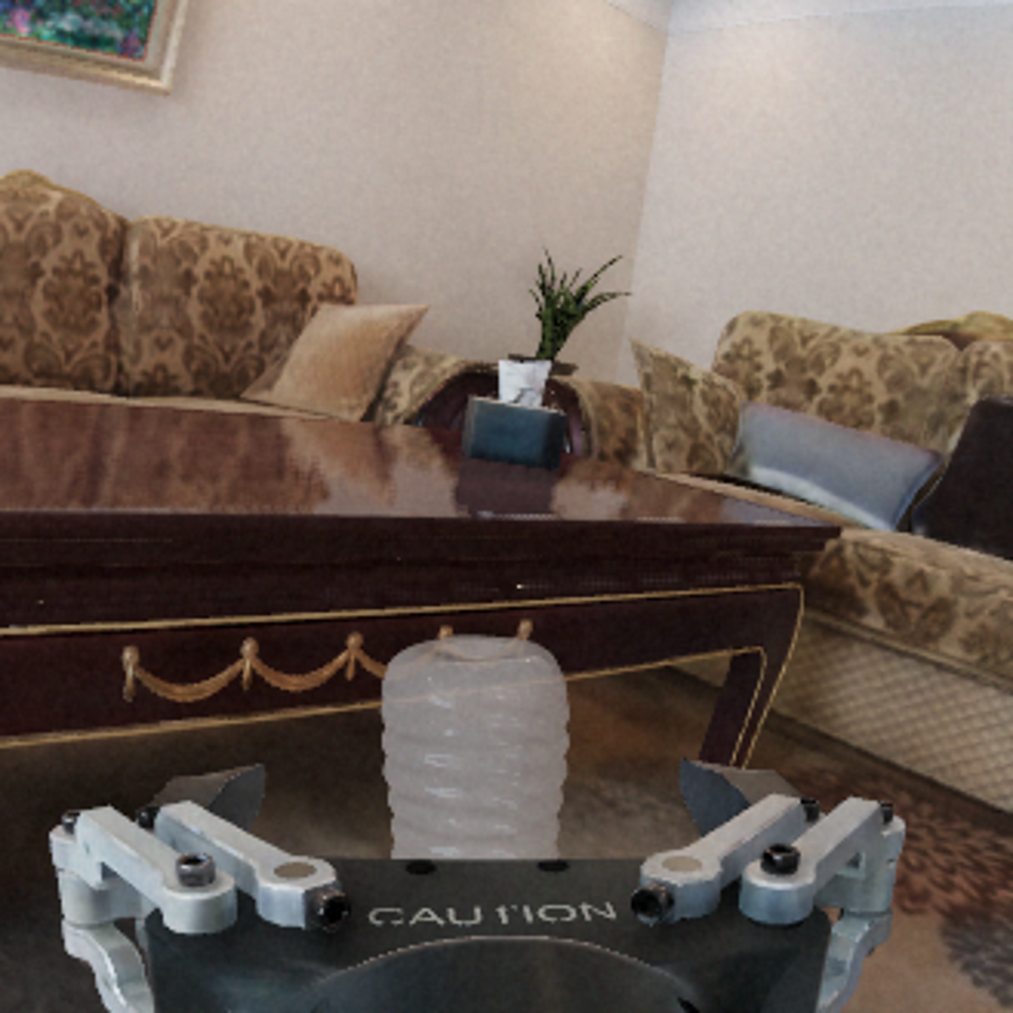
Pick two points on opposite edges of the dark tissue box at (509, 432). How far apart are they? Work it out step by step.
Real span ≈ 15.1 cm
Opposite edges: (465, 425), (562, 441)
Span in the image = √((562 - 465)² + (441 - 425)²) = 98 px
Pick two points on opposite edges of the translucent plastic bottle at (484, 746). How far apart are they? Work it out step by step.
Real span ≈ 5.4 cm
Opposite edges: (382, 746), (568, 746)
Span in the image = 568 - 382 = 186 px
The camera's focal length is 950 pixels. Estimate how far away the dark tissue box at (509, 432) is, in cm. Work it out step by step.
Distance = focal length × real span / span in the image = 950 × 15.1 / 98 = 146.4 cm
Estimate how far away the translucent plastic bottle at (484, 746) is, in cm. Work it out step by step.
Distance = focal length × real span / span in the image = 950 × 5.4 / 186 = 27.6 cm
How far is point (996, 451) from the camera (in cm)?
174.4
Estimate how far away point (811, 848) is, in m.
0.12
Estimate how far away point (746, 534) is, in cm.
120.2
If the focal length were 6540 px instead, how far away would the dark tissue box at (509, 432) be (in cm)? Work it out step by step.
Distance = focal length × real span / span in the image = 6540 × 15.1 / 98 = 1007.7 cm
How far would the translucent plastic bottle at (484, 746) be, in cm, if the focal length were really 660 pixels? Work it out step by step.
Distance = focal length × real span / span in the image = 660 × 5.4 / 186 = 19.2 cm
